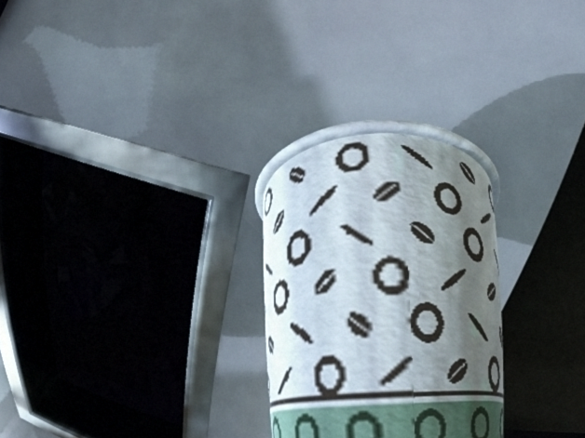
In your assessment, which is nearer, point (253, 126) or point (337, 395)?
point (337, 395)

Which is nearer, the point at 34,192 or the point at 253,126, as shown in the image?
the point at 253,126

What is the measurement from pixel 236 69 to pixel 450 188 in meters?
0.124

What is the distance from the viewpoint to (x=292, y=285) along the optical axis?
0.111 m

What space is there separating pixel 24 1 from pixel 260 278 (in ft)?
0.689

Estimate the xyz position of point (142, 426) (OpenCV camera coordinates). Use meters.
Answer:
(-0.144, 0.190, 0.352)

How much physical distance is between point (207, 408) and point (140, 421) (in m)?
0.130

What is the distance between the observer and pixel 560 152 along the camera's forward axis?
18.3 cm

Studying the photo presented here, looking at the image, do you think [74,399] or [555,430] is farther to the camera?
[555,430]

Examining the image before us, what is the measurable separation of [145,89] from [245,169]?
0.215ft

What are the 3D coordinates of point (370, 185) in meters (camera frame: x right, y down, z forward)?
(0.020, -0.009, 0.110)

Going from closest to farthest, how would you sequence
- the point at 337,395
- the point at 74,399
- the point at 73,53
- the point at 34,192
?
the point at 337,395 < the point at 73,53 < the point at 34,192 < the point at 74,399

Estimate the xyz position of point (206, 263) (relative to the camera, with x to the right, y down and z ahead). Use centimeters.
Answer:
(-4.7, 2.4, 23.1)

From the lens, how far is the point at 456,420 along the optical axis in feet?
0.277

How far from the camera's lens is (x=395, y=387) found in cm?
8.8

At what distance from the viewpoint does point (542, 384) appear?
50.14 inches

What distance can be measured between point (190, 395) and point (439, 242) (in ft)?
0.761

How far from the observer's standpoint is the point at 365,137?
11.7 cm

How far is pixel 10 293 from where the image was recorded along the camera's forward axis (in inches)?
10.85

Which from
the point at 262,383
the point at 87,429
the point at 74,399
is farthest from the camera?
the point at 74,399

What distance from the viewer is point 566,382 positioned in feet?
4.139

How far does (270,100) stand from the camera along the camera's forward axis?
0.642 ft

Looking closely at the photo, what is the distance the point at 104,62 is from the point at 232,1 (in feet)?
0.244
